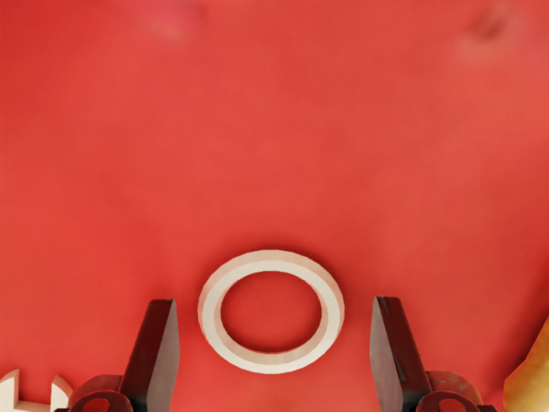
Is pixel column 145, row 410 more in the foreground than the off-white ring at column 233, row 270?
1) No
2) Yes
2
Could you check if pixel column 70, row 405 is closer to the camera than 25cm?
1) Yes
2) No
1
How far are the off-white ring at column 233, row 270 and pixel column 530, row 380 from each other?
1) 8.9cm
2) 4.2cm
1
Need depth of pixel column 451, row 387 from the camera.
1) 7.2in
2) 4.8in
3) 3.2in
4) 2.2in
2
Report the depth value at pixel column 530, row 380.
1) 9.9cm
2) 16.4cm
2
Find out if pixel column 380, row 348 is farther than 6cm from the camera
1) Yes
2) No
1
